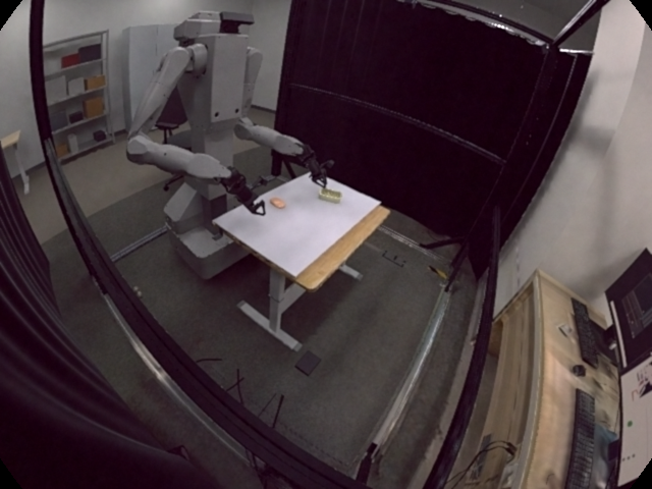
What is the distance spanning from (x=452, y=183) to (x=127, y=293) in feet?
8.175

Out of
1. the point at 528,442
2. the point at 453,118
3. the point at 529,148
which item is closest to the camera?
the point at 528,442

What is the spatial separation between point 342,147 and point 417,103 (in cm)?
92.5

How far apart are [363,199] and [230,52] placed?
1.066 m

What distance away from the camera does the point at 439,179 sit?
7.584ft

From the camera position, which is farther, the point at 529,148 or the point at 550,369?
the point at 529,148

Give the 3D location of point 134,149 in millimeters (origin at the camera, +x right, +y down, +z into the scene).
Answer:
(-737, -368, 809)

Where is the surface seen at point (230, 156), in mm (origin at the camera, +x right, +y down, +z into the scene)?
(-523, -484, 1359)

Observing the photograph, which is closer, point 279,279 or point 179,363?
point 179,363

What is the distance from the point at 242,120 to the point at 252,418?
1.479 m

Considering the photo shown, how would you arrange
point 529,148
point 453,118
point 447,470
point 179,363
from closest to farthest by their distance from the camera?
point 179,363 < point 447,470 < point 529,148 < point 453,118

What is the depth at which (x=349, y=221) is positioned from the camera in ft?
4.401

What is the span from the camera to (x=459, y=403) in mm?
616

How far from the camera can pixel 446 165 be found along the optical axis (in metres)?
2.203

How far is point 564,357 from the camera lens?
70.0 cm

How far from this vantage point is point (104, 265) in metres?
0.370

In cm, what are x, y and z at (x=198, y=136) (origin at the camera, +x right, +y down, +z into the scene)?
(-64.9, -55.1, 118.2)

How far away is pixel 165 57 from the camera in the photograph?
31.03 inches

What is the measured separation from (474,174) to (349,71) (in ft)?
4.956

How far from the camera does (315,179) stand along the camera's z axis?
133.7 centimetres

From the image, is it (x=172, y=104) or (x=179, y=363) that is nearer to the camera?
(x=179, y=363)

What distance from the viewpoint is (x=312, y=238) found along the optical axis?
3.883 feet

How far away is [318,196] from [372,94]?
1.426 meters
